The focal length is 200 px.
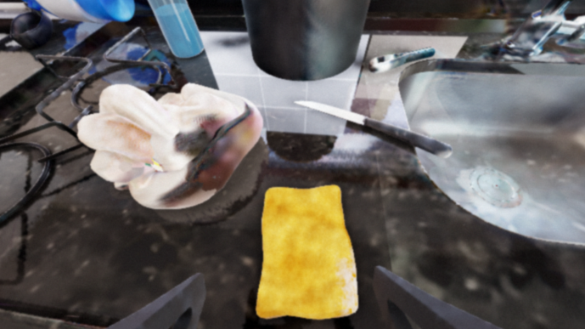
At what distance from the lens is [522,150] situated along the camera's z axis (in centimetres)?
41.5

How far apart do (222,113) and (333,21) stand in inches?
7.26

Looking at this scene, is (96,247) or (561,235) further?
(561,235)

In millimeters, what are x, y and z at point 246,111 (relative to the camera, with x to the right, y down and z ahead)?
(-49, -54, 209)

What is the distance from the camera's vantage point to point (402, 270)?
6.36 inches

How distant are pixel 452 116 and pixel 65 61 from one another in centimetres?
73.5

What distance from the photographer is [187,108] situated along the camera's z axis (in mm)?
183

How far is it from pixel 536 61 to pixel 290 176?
0.448 metres

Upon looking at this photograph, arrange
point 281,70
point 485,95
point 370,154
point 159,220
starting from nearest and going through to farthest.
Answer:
1. point 159,220
2. point 370,154
3. point 281,70
4. point 485,95

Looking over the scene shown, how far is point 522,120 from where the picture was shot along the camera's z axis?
0.410 metres

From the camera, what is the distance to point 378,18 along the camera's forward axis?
395 mm

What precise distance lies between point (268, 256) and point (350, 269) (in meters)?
0.063

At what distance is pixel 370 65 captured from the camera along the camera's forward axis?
1.036ft

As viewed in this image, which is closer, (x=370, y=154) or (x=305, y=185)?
(x=305, y=185)

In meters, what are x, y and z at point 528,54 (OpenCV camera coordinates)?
(0.390, -0.180, 0.343)

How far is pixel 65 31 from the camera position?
1.296 ft

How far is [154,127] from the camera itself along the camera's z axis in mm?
155
